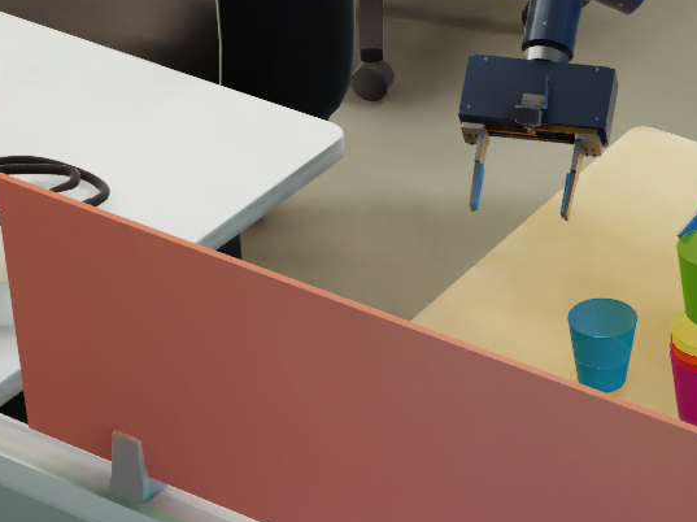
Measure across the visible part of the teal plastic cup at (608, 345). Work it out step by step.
Actual size ≈ 6.6 cm
Opposite edges: (571, 339), (631, 350)
Apparent size = √((631 − 571)² + (350 − 339)²) = 61 px
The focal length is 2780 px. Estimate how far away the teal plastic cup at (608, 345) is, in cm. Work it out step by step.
Distance from the camera = focal length × actual size ÷ apparent size = 2780 × 6.6 ÷ 61 = 300.8 cm
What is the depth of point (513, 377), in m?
2.402
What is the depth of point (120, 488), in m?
2.756
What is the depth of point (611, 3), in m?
3.083
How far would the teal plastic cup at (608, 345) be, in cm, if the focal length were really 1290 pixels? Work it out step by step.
Distance from the camera = focal length × actual size ÷ apparent size = 1290 × 6.6 ÷ 61 = 139.6 cm
